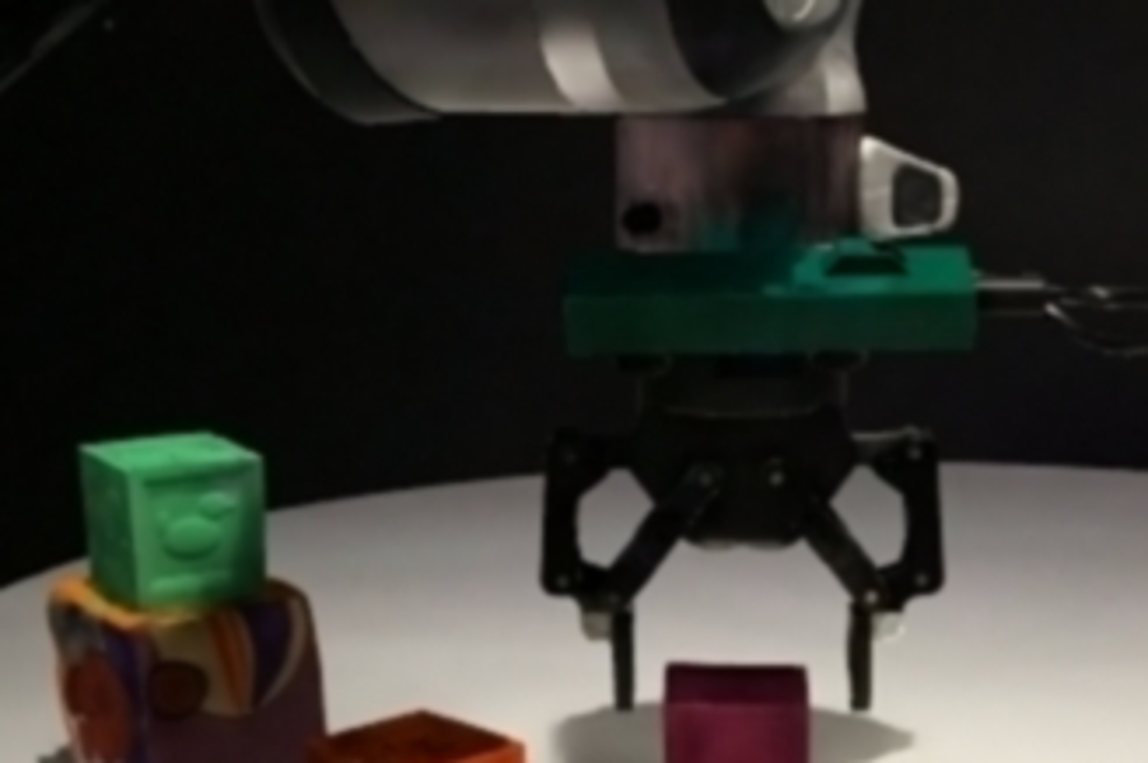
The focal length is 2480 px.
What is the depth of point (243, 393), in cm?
191.3
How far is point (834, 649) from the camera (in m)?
1.173
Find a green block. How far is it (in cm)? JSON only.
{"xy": [166, 516], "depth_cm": 92.5}
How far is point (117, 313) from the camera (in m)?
1.927
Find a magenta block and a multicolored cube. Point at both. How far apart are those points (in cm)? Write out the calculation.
Magenta block: at (761, 736), depth ~ 90.7 cm
Multicolored cube: at (166, 708), depth ~ 91.9 cm
Gap in the image plane ~ 22.1 cm
Depth gap = 91.9 - 90.7 = 1.2 cm
Straight-line distance = sqrt(gap in the image plane**2 + depth gap**2) = sqrt(22.1**2 + 1.2**2) = 22.1 cm
